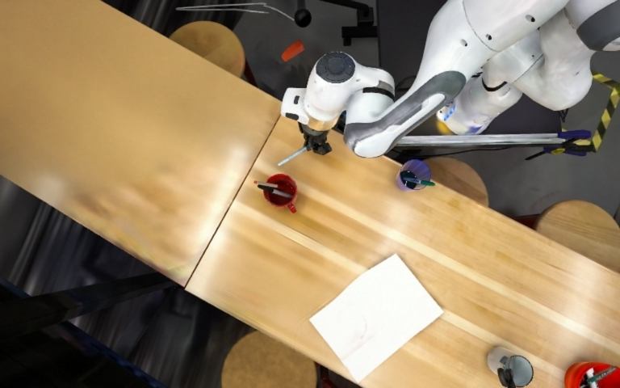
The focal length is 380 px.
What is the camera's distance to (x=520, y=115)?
114.8 cm

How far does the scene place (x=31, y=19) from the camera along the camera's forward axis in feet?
3.771

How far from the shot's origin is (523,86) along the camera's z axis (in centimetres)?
80.9

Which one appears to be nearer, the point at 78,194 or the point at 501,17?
the point at 501,17

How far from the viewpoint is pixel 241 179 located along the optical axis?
1.078m

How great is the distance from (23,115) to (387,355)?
1.240m

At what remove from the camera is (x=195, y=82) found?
112.1 centimetres

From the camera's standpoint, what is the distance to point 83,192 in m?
1.072

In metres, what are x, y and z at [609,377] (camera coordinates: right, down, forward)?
(0.773, 0.472, 0.976)

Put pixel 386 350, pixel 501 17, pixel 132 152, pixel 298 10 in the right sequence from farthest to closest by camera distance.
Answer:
pixel 132 152 → pixel 386 350 → pixel 298 10 → pixel 501 17

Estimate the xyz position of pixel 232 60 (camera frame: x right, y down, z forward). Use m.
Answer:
(-0.303, -0.520, 1.469)

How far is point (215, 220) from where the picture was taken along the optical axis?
1.061 meters

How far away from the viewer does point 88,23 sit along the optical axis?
1.148 meters

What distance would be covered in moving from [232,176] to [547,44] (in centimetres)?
79.4

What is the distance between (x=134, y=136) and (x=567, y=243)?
4.946ft

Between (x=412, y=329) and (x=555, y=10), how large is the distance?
0.801m
